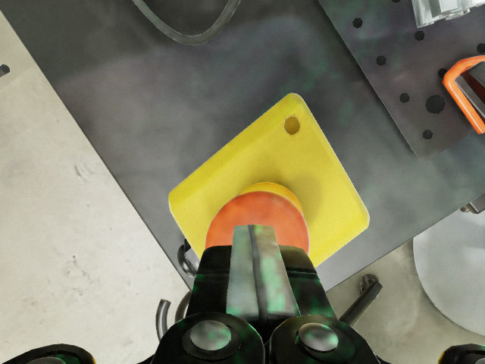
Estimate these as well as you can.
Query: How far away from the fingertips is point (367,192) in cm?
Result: 14.5 centimetres
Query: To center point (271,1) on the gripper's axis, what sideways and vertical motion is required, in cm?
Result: right by 1.5 centimetres, then up by 9.4 centimetres
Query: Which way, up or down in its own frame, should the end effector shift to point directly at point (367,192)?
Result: down
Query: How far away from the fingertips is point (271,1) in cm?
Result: 17.5 centimetres
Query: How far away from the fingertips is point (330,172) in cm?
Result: 7.6 centimetres
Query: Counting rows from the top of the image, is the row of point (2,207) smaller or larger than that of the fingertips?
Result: smaller
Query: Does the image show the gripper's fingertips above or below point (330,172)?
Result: below
